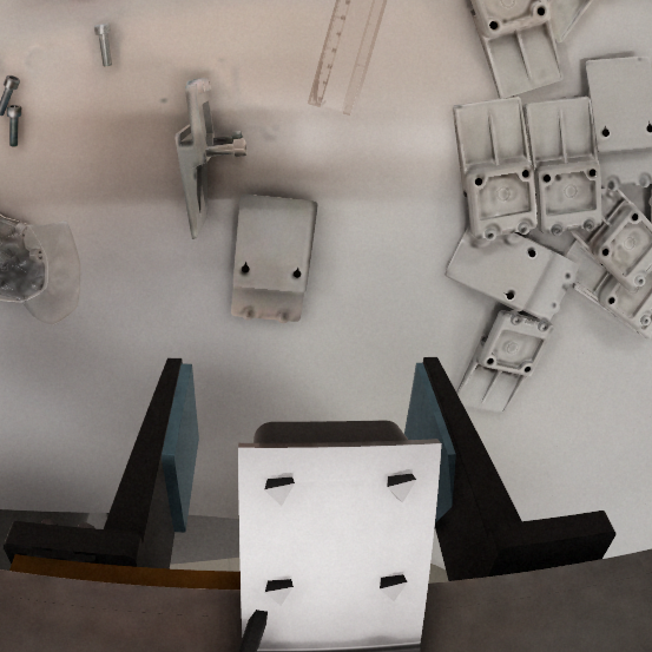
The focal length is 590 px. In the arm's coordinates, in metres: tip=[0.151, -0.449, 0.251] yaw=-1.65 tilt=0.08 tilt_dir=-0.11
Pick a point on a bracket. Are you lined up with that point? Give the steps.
Bracket: pixel (272, 257)
Where the gripper would land: (285, 216)
Offset right in the picture ~ -0.007 m
Offset up in the picture ~ -0.027 m
Picture right, in the arm's axes = (cos(yaw), sin(yaw)) = (cos(-1.65), sin(-1.65)) = (-0.079, -0.997)
Picture up, in the arm's axes = (-sin(yaw), cos(yaw)) = (0.997, -0.079)
Move = offset right * picture right + offset up * picture up = -0.007 * (-0.079, -0.997) + (-0.027) * (0.997, -0.079) = (-0.026, 0.009) m
Target = tip + move = (0.151, -0.449) + (-0.026, 0.009) = (0.125, -0.440) m
Length of the move = sqrt((-0.026)**2 + 0.009**2) = 0.028 m
Lined up (within 0.02 m)? 0.028 >= 0.02, so no
